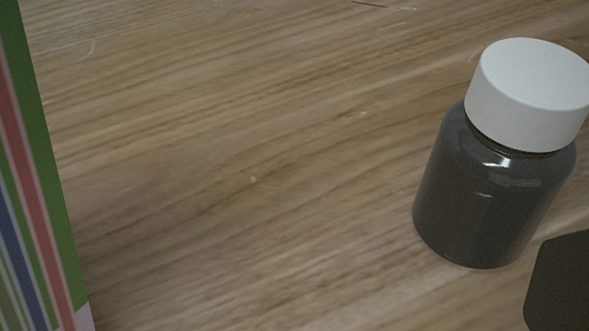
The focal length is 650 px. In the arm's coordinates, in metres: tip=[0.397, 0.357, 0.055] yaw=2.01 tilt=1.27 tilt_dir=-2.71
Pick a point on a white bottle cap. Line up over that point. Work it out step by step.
White bottle cap: at (506, 80)
Spot straight below the gripper: below the picture
Error right in the picture ≈ 0.086 m
Error up in the picture ≈ 0.115 m
Picture right, in the arm's axes = (cos(yaw), sin(yaw)) = (cos(2.01), sin(2.01)) = (-0.425, 0.905)
Picture up, in the arm's axes = (-sin(yaw), cos(yaw)) = (-0.905, -0.425)
Move = error right × picture right + error up × picture up = 0.086 × (-0.425, 0.905) + 0.115 × (-0.905, -0.425) = (-0.141, 0.029) m
New position = tip + move = (0.397, 0.357) + (-0.141, 0.029) = (0.256, 0.386) m
Distance to move = √((-0.141)² + 0.029²) = 0.144 m
Lined up before the move (within 0.02 m)? 0.144 ≥ 0.02, so no
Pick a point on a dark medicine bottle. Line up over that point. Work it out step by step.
Dark medicine bottle: at (469, 180)
Spot straight below the gripper: below the picture
Error right in the picture ≈ 0.082 m
Error up in the picture ≈ 0.105 m
Picture right, in the arm's axes = (cos(yaw), sin(yaw)) = (cos(2.01), sin(2.01)) = (-0.425, 0.905)
Picture up, in the arm's axes = (-sin(yaw), cos(yaw)) = (-0.905, -0.425)
Move = error right × picture right + error up × picture up = 0.082 × (-0.425, 0.905) + 0.105 × (-0.905, -0.425) = (-0.130, 0.030) m
New position = tip + move = (0.397, 0.357) + (-0.130, 0.030) = (0.267, 0.387) m
Distance to move = √((-0.130)² + 0.030²) = 0.133 m
Lined up before the move (within 0.02 m)? 0.133 ≥ 0.02, so no
